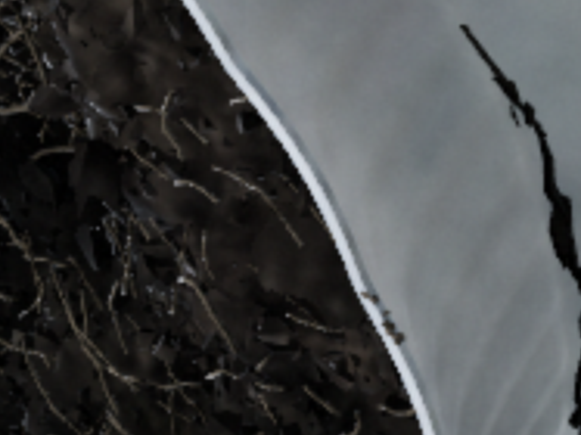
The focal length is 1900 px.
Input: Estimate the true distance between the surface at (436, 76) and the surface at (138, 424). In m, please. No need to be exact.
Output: 0.06 m
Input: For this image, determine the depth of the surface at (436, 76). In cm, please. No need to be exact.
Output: 13 cm
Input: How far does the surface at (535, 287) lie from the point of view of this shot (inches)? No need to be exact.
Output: 5 in
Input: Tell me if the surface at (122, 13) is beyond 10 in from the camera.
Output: no
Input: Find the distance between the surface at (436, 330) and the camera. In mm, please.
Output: 119 mm
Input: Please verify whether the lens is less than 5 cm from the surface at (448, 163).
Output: no
